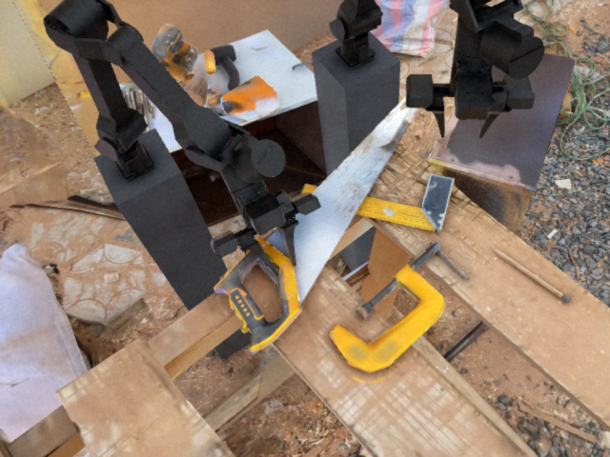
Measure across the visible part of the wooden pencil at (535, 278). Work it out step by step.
Physical size ≈ 14.6 cm
Edge pixels: (491, 248), (569, 301)
Size in pixels = √((569 − 491)² + (301 − 248)²) = 94 px
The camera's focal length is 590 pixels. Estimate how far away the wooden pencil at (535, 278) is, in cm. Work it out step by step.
Distance from the camera = focal length × physical size / size in pixels = 590 × 14.6 / 94 = 91.6 cm
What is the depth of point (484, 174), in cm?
146.7
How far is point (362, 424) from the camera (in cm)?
87.5
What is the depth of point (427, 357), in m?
1.70
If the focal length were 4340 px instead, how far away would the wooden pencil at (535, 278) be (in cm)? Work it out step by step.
Distance from the camera = focal length × physical size / size in pixels = 4340 × 14.6 / 94 = 674.1 cm
